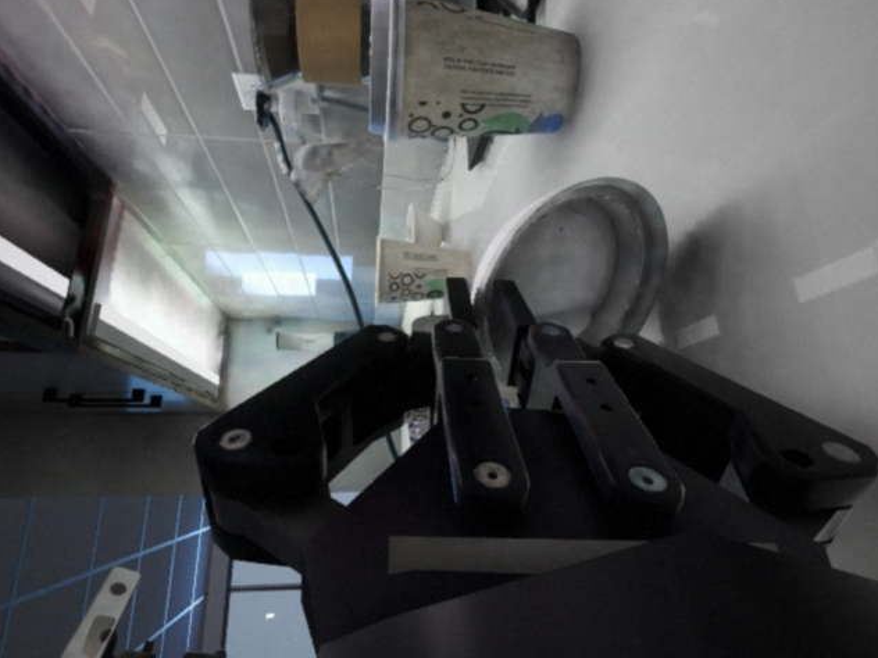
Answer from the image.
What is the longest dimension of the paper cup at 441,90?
It measures roughly 107 millimeters.
